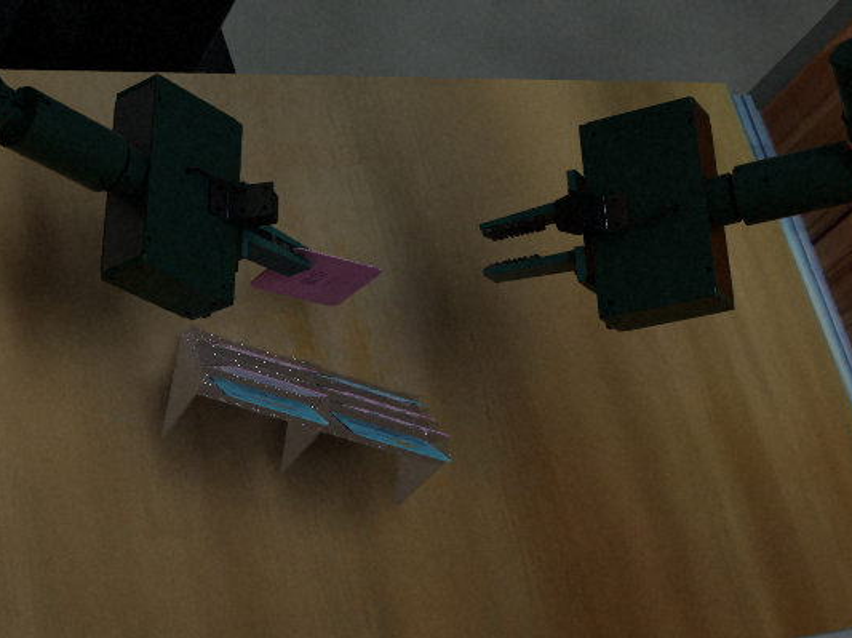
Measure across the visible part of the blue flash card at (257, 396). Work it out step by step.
True size ~ 8.1 cm
Endpoints: (215, 384), (321, 416)
Size in the image = sqrt((321 - 215)**2 + (416 - 384)**2) = 111 px
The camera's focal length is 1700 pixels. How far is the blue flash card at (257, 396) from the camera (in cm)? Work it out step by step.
Depth = focal length * true size / size in the image = 1700 * 8.1 / 111 = 124.1 cm
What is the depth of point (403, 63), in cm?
262.0
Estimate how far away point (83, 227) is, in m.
1.37
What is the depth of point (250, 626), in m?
1.27
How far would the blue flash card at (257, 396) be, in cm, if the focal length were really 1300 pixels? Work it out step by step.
Depth = focal length * true size / size in the image = 1300 * 8.1 / 111 = 94.9 cm
